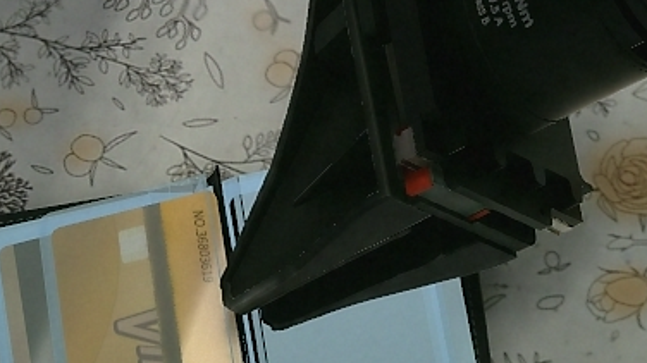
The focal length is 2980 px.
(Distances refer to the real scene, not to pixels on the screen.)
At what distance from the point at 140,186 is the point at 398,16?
0.446ft

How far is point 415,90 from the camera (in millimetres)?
836

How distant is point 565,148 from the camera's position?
34.77 inches

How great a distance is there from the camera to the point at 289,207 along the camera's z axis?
2.907ft

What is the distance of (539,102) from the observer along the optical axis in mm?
847

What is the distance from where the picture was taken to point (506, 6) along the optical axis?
0.835m

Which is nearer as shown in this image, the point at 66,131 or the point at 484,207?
the point at 484,207

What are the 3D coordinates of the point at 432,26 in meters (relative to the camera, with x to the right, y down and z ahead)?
(0.031, -0.044, 0.846)

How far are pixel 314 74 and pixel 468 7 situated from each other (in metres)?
0.062

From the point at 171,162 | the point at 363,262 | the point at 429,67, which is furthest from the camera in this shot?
the point at 171,162

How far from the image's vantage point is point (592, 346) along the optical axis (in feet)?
2.950

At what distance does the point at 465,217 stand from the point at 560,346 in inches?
2.58

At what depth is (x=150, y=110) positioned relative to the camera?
3.140 ft

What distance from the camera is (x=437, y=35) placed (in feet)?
2.777

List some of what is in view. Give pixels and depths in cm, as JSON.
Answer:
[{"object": "gold card", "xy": [183, 253], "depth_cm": 91.7}]

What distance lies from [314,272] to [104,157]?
11.0cm

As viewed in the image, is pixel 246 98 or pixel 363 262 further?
pixel 246 98

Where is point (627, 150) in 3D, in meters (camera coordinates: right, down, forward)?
(0.094, -0.010, 0.924)
